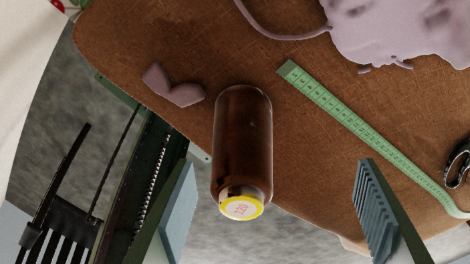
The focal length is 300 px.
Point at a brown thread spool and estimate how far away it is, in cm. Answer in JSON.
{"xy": [239, 113], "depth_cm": 24.3}
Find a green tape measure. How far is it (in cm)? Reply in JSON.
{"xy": [351, 119], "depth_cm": 30.2}
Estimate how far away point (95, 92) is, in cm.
116.6
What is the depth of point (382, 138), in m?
0.319
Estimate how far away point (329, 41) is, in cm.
24.8
